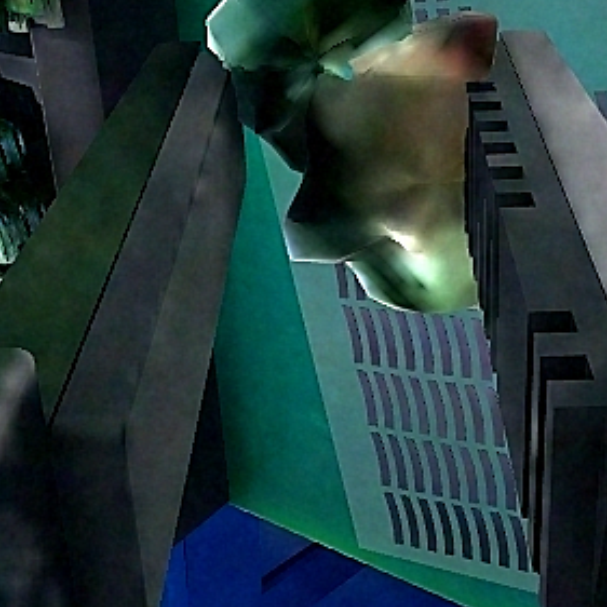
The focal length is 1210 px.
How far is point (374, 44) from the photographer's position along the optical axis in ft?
0.296

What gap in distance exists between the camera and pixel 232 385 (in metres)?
0.332

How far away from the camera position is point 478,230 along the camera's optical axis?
8.0cm

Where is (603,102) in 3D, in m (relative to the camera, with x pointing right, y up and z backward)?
(0.057, 0.038, -0.226)

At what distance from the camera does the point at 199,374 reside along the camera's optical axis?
0.072 meters

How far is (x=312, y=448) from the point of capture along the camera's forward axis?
0.322 m

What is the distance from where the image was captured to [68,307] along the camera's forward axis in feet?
0.192

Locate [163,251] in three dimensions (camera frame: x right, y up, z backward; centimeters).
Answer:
(-0.7, 0.3, -6.4)

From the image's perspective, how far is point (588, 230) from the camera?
0.063m

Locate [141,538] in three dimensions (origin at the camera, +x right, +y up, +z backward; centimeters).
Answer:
(-0.7, -1.0, -5.3)

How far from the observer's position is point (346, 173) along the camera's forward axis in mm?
92

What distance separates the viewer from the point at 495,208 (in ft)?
0.225
